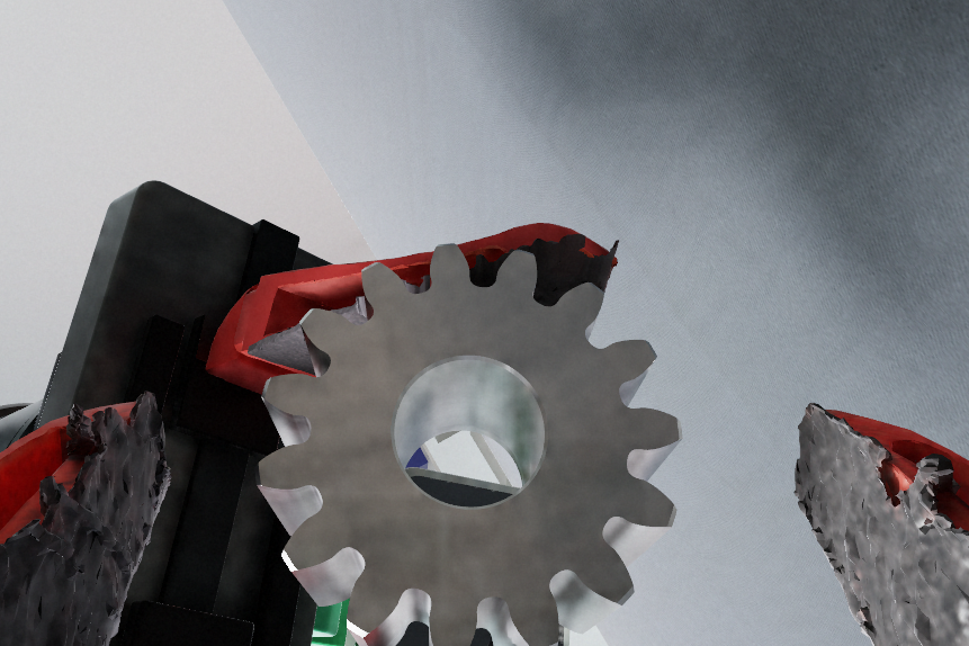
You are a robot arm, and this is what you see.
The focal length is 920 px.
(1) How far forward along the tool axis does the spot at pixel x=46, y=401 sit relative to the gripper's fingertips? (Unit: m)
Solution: Approximately 0.054 m.
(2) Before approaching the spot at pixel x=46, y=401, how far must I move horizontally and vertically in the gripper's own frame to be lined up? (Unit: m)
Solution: 0.070 m to the left and 0.017 m down.
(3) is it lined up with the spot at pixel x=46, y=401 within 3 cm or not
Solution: No.
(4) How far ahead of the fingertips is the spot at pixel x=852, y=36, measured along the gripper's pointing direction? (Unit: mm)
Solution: Approximately 119 mm.
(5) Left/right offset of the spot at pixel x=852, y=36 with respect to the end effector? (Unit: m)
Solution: 0.083 m to the right.
